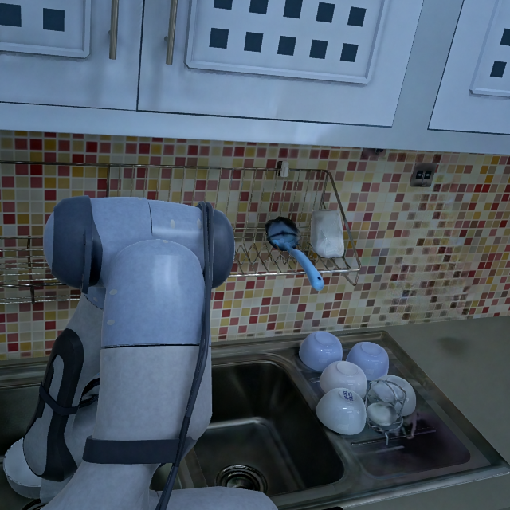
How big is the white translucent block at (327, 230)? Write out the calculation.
True size ≈ 10.4 cm
Edges: (327, 208), (327, 257)
Apparent size = 257 - 208 = 49 px
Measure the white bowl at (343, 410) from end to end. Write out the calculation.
True size ≈ 10.5 cm
Edges: (320, 399), (365, 422)
Apparent size = √((365 - 320)² + (422 - 399)²) = 51 px
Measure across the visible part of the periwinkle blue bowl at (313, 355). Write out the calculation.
True size ≈ 10.3 cm
Edges: (301, 360), (338, 340)
Apparent size = √((338 - 301)² + (360 - 340)²) = 42 px
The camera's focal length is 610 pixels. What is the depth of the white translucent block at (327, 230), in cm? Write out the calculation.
Distance = focal length × true size / apparent size = 610 × 10.4 / 49 = 129.5 cm
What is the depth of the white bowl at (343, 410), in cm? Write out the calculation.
Distance = focal length × true size / apparent size = 610 × 10.5 / 51 = 125.6 cm
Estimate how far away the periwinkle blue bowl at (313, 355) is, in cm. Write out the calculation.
Distance = focal length × true size / apparent size = 610 × 10.3 / 42 = 149.6 cm
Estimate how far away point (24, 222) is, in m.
1.19
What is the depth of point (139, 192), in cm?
124.7
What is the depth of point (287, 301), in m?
1.52
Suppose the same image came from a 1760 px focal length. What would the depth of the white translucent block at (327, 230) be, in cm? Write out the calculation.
Distance = focal length × true size / apparent size = 1760 × 10.4 / 49 = 373.6 cm
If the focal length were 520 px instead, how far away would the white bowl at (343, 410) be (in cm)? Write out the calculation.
Distance = focal length × true size / apparent size = 520 × 10.5 / 51 = 107.1 cm
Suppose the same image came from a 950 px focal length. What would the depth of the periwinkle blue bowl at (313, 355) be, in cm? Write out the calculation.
Distance = focal length × true size / apparent size = 950 × 10.3 / 42 = 233.0 cm
